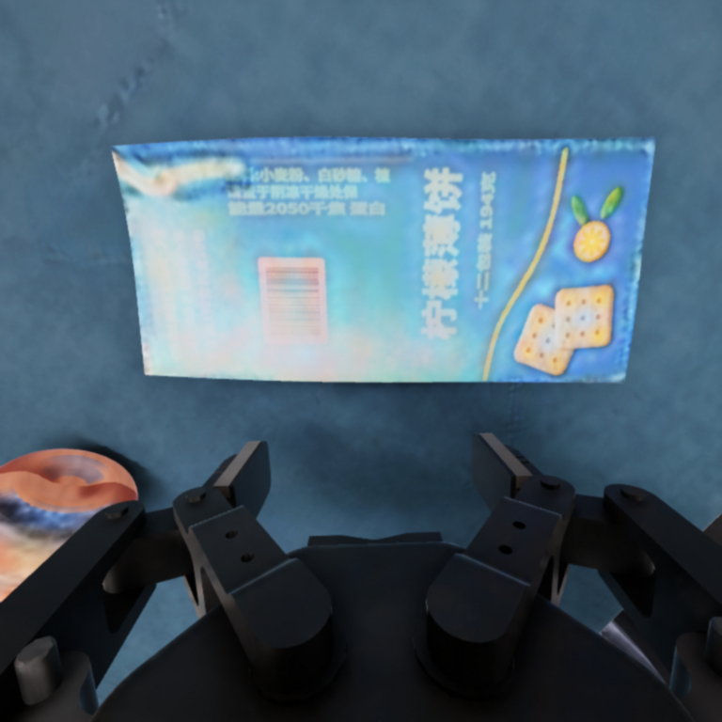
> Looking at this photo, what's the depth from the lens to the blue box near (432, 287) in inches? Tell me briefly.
Looks like 5.8 inches.
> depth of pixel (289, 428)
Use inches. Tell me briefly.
Somewhere near 7.7 inches.
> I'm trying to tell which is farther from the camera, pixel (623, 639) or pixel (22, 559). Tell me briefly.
Pixel (623, 639), it's more distant.
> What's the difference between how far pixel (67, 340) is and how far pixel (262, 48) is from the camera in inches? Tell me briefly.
1.0 inches behind.
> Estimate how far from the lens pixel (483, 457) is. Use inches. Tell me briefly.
Its depth is about 5.1 inches.
